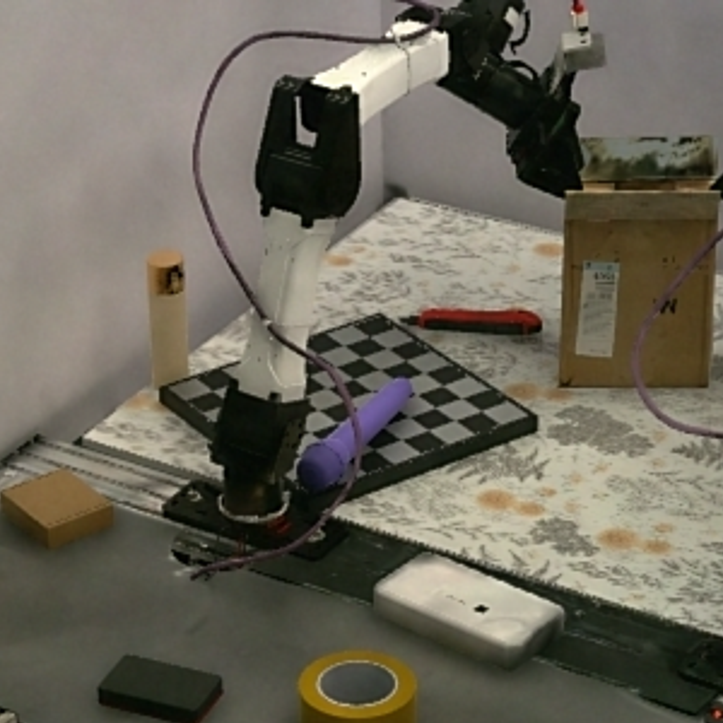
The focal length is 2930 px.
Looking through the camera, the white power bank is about 2.89 metres away.
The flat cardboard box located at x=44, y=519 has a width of 0.09 metres.
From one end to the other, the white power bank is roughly 0.18 metres.
